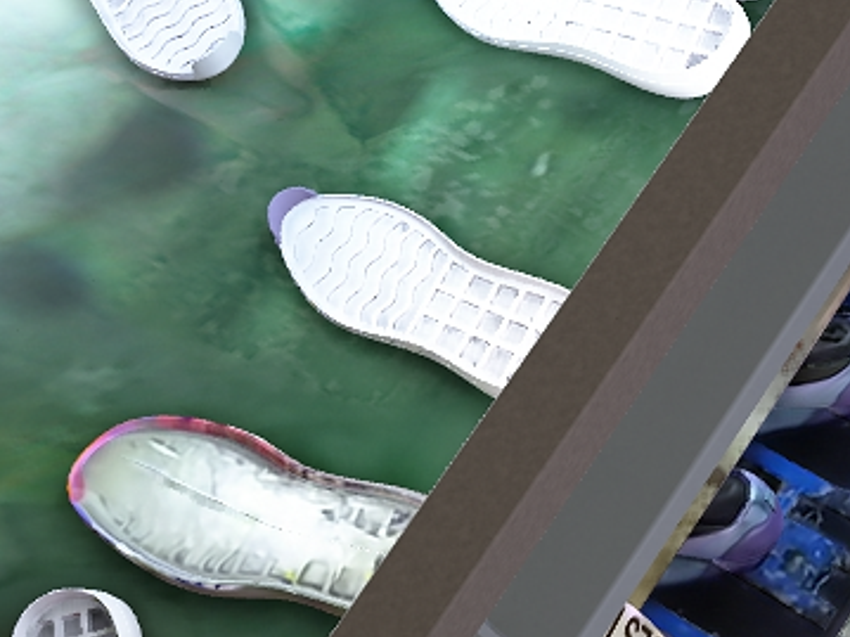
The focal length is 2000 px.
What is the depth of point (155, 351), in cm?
120.3
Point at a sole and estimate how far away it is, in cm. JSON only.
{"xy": [143, 10], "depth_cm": 131.3}
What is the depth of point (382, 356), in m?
1.165
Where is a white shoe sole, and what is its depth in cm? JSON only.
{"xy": [638, 22], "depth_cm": 121.2}
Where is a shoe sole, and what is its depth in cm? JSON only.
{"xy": [237, 536], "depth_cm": 112.4}
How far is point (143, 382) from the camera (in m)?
1.196
